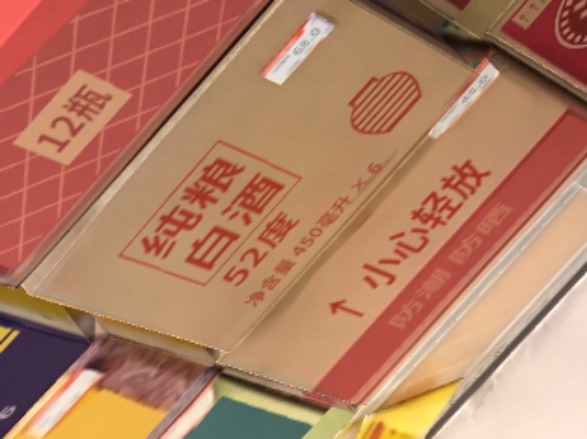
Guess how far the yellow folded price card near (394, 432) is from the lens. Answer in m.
2.67 m

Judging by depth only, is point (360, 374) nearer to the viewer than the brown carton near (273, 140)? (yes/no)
no

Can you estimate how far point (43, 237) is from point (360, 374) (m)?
0.62 m

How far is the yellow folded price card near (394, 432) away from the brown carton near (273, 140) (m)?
0.59 m

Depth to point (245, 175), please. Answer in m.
2.20 m

